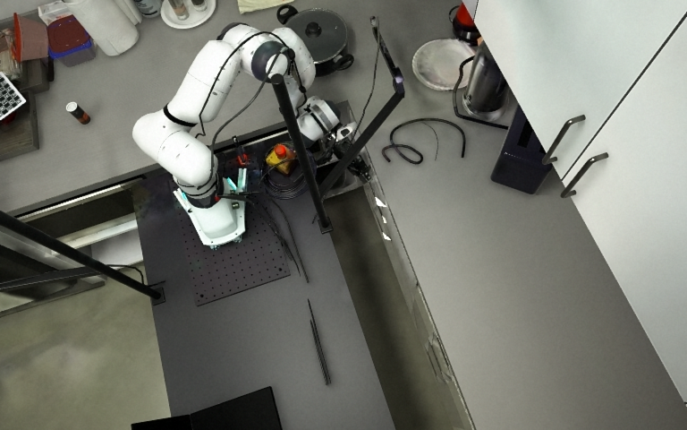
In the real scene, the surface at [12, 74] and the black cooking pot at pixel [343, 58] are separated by 4.2 ft, point to point.
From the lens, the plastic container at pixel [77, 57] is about 6.3 ft away.
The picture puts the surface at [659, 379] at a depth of 4.5 ft.
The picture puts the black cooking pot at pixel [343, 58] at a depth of 5.7 ft.
